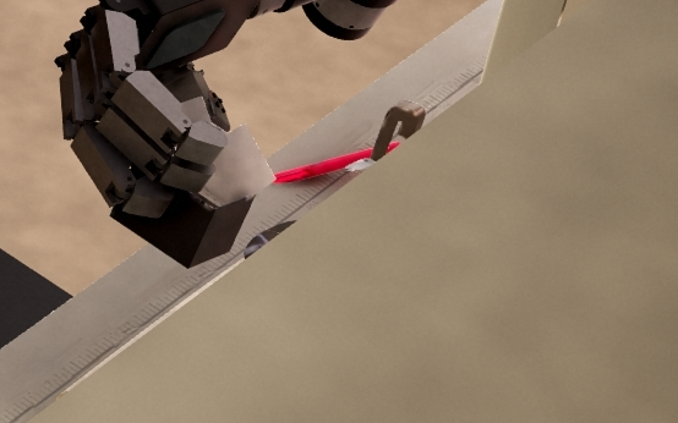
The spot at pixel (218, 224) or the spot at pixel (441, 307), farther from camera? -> spot at pixel (218, 224)
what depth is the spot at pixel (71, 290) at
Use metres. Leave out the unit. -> 3.83
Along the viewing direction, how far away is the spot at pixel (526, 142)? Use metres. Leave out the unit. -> 1.15
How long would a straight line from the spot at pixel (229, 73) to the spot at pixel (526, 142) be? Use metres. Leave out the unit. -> 3.05
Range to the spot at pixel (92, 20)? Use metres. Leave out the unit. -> 2.48
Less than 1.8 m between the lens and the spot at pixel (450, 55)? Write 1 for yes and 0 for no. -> 0
